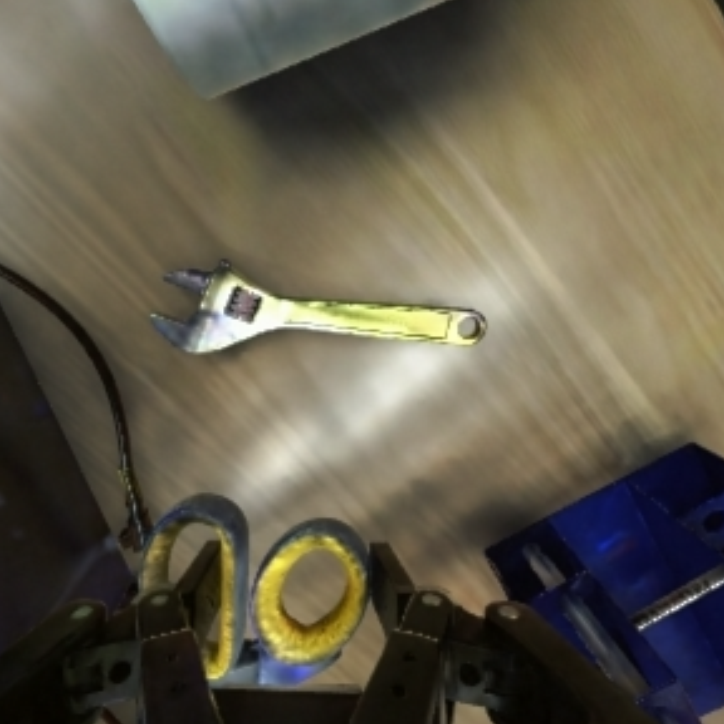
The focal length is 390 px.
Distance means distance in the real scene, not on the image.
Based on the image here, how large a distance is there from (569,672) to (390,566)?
5.7 centimetres

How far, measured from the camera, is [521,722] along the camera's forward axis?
0.352 feet

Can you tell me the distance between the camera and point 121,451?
0.586 ft

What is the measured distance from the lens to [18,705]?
2.84 inches

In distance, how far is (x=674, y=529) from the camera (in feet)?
0.693

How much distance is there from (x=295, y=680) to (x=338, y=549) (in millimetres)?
59

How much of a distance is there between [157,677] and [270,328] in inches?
4.97

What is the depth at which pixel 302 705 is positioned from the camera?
0.262ft

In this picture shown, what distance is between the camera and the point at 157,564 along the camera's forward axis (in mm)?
128

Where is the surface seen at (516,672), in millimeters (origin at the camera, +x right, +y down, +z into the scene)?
(35, 77, 108)

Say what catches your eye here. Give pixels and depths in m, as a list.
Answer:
- wrench [403,318]: 0.184 m
- black cable [142,521]: 0.188 m

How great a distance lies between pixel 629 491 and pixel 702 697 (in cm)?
16.7

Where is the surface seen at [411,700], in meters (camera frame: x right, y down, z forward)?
(0.006, 0.061, 0.076)

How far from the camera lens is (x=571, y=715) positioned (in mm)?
88

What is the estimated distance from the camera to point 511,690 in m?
0.108
